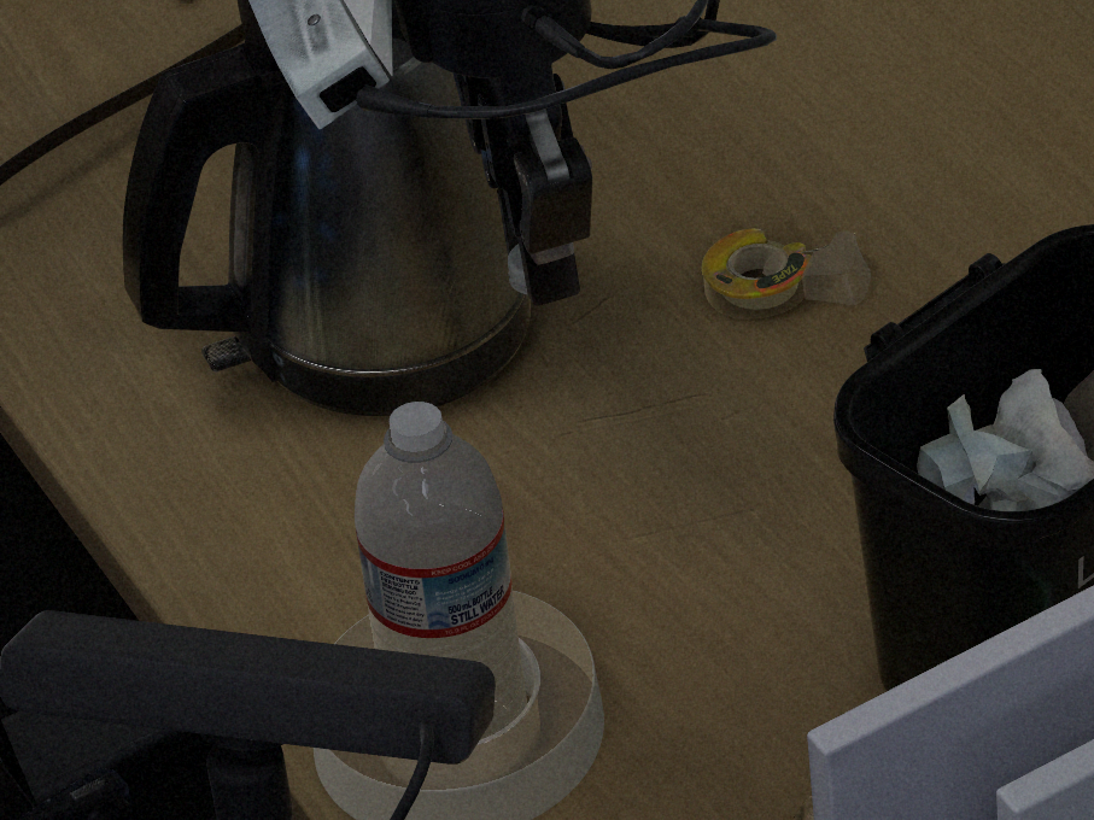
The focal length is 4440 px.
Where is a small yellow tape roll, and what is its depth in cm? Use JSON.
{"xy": [725, 259], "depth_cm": 221.4}
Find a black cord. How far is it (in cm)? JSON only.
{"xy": [218, 45], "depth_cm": 239.4}
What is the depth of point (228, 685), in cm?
157.6
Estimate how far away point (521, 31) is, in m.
1.78
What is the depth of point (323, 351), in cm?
214.3
